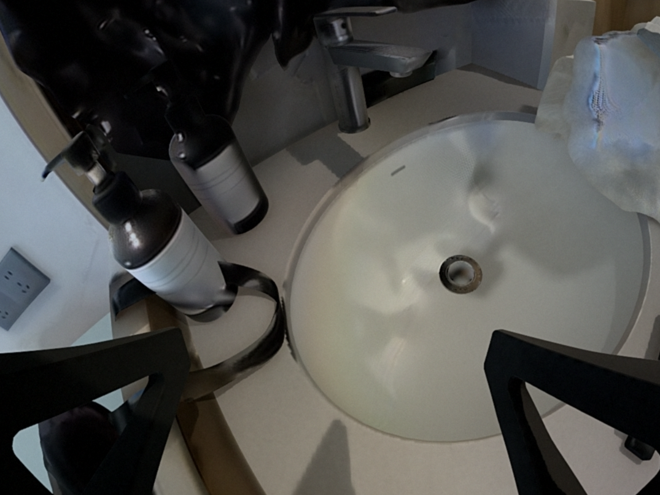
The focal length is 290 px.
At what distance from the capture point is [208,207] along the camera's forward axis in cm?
25.4

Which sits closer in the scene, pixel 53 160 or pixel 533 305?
pixel 53 160

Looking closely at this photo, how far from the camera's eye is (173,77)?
0.571 ft

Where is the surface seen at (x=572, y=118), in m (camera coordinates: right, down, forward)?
(0.262, -0.139, 0.220)

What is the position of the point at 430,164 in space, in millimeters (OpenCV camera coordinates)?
(133, -111, 366)

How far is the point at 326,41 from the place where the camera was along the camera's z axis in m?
0.253

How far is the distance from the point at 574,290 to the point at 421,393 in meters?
0.217

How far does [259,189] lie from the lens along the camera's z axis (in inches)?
10.85

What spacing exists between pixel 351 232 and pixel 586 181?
0.331m

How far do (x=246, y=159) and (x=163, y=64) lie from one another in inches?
4.54

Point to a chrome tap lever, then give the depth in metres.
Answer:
[364, 10], 0.190 metres

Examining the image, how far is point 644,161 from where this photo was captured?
172mm

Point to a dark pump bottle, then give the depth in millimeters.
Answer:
[174, 265], 177 millimeters

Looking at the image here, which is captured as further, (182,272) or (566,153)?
(566,153)

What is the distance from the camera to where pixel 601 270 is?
233mm

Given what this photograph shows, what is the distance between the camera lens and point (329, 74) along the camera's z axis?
0.290 m

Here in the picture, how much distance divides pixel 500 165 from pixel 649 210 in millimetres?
228

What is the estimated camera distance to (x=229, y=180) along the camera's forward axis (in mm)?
237

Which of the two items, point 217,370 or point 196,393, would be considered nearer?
point 196,393
